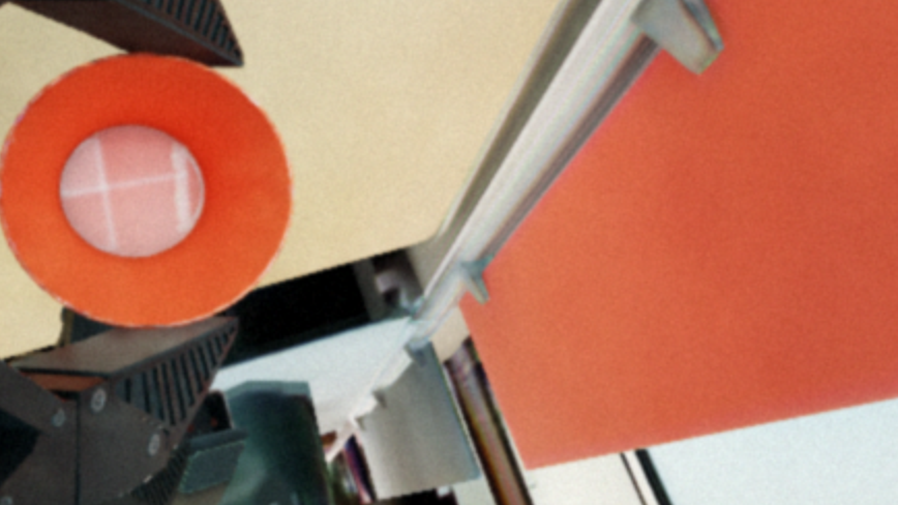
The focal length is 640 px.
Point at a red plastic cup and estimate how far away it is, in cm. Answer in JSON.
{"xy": [81, 193], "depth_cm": 23.9}
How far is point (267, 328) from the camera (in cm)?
146.2
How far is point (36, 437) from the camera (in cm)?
11.2
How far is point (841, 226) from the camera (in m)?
0.426
